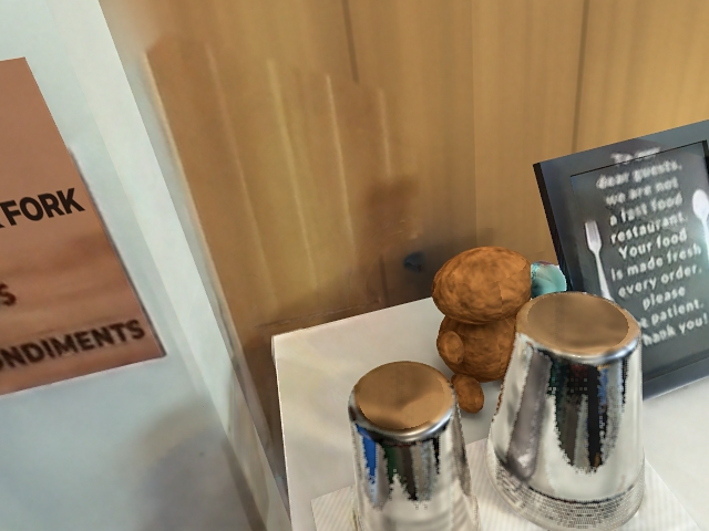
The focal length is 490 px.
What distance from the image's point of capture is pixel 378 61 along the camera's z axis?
0.385 m

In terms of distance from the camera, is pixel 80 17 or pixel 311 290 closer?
pixel 80 17

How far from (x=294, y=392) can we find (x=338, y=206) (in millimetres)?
166

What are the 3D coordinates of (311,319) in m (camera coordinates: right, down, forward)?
(-0.043, 0.054, 0.490)

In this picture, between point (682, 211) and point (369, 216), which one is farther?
point (369, 216)

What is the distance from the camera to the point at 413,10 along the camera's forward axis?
1.222ft

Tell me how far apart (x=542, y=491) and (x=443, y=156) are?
0.930ft

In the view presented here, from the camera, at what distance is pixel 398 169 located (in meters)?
0.432

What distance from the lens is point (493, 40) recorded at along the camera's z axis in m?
0.395

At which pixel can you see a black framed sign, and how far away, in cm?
[663,250], 32.5 cm

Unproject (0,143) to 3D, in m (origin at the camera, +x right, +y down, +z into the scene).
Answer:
(-0.190, -0.066, 0.264)

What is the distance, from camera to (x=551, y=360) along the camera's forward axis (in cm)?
22.3

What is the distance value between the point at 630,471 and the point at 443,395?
0.383 ft

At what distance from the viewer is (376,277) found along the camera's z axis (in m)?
0.482

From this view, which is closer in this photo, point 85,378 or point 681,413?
point 681,413

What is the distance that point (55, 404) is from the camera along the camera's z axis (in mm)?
353

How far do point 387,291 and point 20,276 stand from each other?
306mm

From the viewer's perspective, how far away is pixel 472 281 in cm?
30.5
